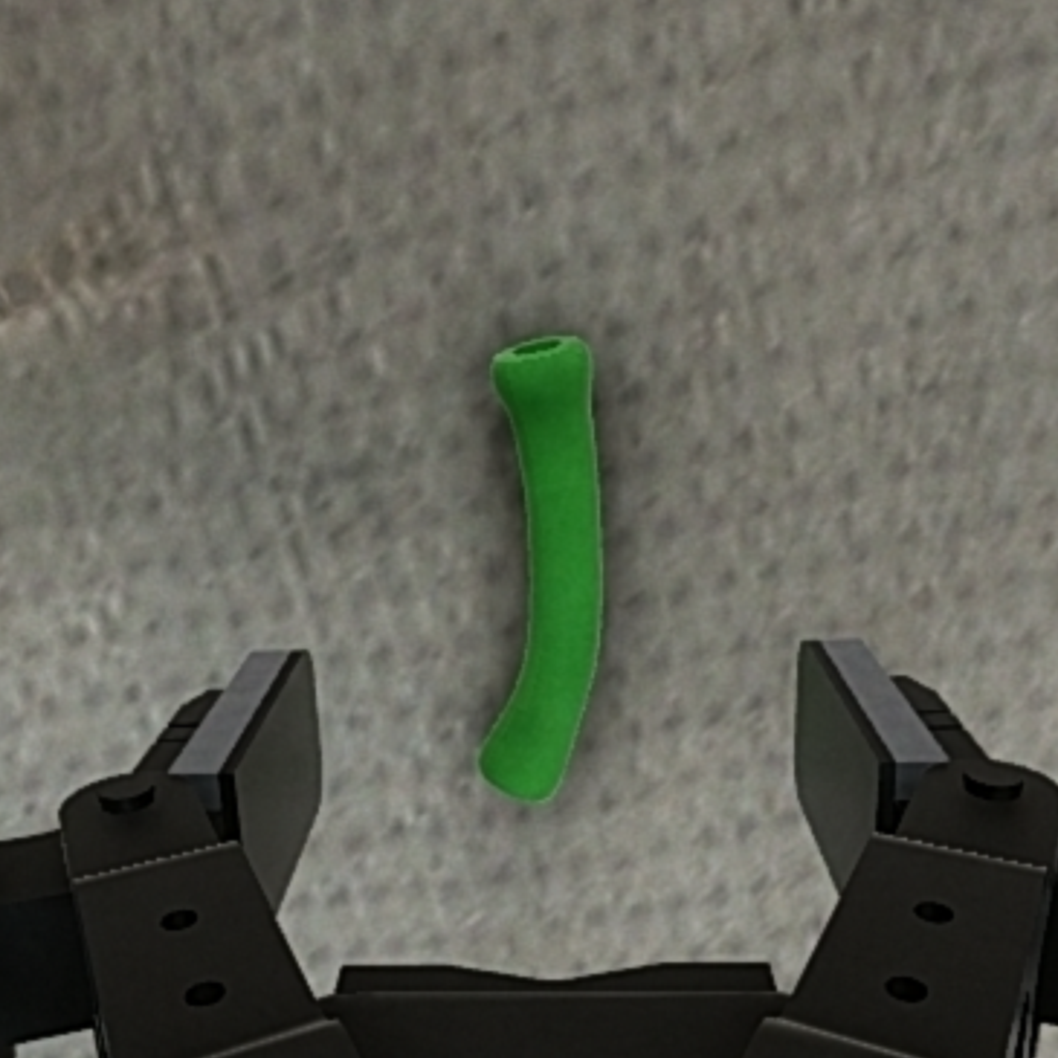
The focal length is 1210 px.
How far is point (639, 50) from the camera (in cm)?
18.9
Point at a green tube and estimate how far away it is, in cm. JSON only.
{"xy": [543, 442], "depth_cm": 19.4}
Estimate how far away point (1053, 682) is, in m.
0.22
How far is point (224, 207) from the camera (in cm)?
19.8
